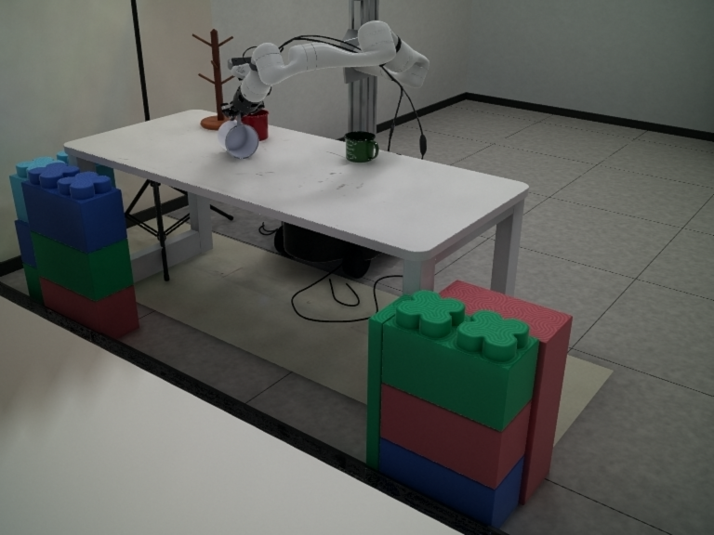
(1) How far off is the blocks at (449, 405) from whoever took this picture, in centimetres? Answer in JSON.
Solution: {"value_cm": 164}
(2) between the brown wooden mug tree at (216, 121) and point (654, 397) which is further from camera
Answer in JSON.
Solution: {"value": "brown wooden mug tree at (216, 121)"}
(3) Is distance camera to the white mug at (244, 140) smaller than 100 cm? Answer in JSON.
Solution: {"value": false}
